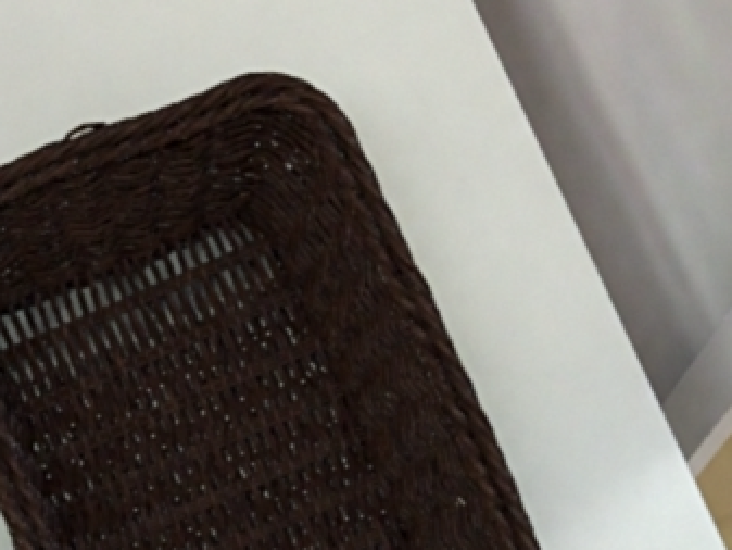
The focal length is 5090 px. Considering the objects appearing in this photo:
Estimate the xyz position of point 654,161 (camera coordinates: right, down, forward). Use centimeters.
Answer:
(12.2, -4.8, 215.1)

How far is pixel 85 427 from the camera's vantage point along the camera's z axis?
2.130 m

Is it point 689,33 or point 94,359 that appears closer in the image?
point 689,33

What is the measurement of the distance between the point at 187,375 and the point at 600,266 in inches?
10.95

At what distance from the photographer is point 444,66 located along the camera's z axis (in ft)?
7.170

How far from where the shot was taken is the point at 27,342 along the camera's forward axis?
2.131 metres

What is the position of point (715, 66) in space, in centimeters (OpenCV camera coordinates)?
(13.6, -8.1, 198.6)

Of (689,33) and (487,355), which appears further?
(487,355)

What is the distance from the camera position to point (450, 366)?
2056 millimetres

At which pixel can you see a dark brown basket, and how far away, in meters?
(85, 207), 2.094 meters

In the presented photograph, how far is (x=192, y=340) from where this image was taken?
2.139 m

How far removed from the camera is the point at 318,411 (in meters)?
2.136

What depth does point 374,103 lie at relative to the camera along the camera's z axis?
7.151 feet

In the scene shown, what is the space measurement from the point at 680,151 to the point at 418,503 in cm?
18.1

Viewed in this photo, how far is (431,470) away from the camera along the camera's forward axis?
2.089 metres

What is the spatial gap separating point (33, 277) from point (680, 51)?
297 millimetres

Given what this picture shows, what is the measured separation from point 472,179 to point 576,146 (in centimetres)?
11.4
